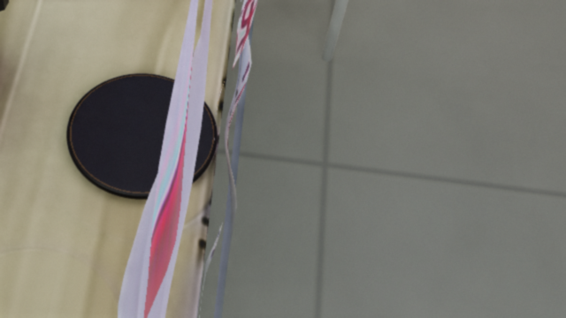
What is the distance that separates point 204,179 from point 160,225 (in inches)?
19.71

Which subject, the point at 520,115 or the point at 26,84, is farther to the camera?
the point at 520,115

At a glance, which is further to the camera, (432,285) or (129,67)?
(432,285)

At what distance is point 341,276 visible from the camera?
1532mm

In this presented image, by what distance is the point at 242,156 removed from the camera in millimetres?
1626

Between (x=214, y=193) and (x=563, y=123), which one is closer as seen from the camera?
(x=214, y=193)

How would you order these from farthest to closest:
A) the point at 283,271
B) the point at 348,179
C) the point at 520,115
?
the point at 520,115 → the point at 348,179 → the point at 283,271

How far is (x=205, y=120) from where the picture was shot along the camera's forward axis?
0.747m

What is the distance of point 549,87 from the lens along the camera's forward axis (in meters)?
1.796

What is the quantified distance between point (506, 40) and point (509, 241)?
43.3 cm

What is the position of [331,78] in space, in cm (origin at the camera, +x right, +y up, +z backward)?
(8.6, 14.4, -174.0)

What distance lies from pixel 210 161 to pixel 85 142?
9.3 cm

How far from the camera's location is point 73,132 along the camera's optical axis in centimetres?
72.7

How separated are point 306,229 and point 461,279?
0.847 feet

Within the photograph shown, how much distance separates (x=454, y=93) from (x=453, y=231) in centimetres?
28.6

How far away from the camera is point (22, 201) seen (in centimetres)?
69.7

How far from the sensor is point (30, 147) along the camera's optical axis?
2.370ft

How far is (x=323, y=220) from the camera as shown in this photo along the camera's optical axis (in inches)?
62.25

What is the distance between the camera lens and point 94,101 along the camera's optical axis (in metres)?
0.744

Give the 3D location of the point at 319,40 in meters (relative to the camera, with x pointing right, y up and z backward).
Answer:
(0.067, 0.216, -1.783)

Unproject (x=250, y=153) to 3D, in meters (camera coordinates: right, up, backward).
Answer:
(-0.054, 0.010, -1.632)

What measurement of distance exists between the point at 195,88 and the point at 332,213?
1185mm

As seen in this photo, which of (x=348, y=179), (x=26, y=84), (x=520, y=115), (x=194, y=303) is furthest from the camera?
(x=520, y=115)
